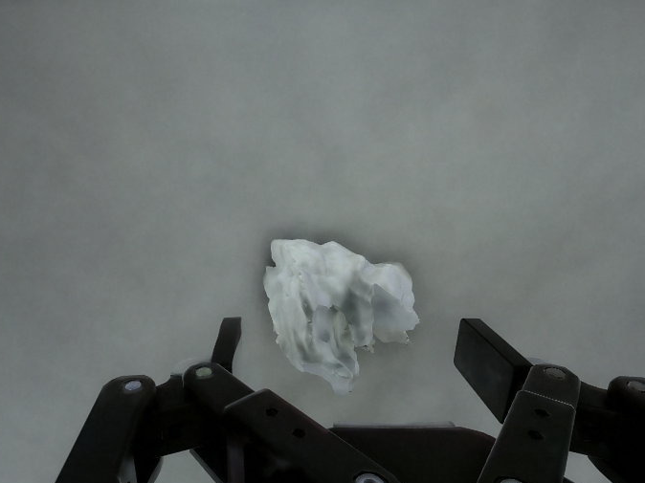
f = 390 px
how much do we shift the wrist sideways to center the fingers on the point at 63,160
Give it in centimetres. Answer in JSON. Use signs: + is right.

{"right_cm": -11.9}

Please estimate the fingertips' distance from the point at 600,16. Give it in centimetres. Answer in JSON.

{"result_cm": 15.0}

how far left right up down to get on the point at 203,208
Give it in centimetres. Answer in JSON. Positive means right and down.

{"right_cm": -6.2, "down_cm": -4.7}

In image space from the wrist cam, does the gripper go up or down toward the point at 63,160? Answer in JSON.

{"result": "up"}

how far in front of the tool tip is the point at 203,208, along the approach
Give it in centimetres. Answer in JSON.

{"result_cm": 2.2}

